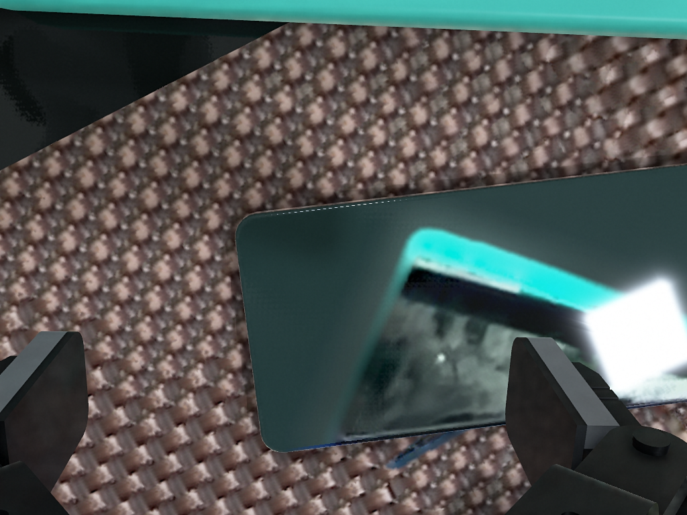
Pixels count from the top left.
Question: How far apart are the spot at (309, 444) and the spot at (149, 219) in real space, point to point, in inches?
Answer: Between the spot at (309, 444) and the spot at (149, 219), the distance is 3.3 inches.

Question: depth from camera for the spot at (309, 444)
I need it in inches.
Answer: From the viewpoint of this photo, the spot at (309, 444) is 9.0 inches away.

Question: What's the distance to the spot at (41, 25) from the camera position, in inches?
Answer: In this image, the depth of the spot at (41, 25) is roughly 8.4 inches.

